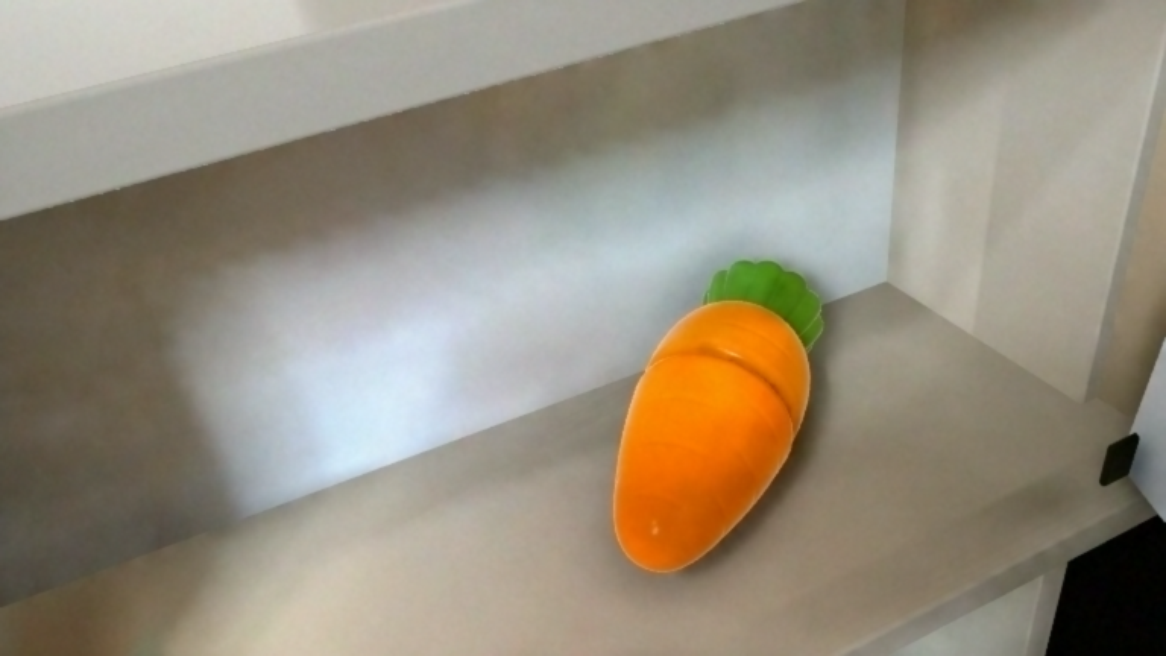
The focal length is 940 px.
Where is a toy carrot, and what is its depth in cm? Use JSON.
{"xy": [674, 456], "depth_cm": 19.0}
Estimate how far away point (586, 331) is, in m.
0.253
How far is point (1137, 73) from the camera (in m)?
0.190
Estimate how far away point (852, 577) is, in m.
0.199
